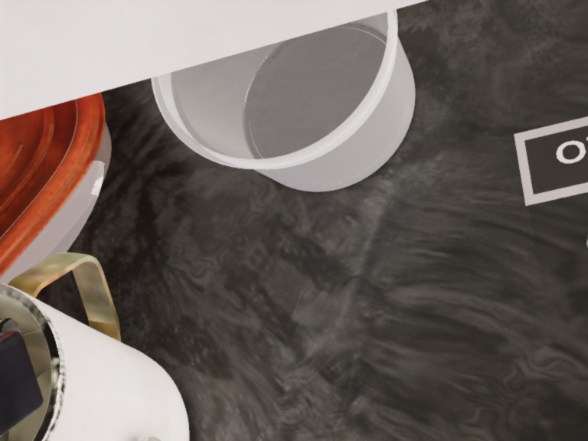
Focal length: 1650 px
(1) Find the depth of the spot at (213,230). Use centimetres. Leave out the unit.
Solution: 79.8
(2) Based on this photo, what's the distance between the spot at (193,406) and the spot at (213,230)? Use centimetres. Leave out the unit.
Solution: 8.6
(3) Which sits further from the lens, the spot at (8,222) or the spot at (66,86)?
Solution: spot at (8,222)
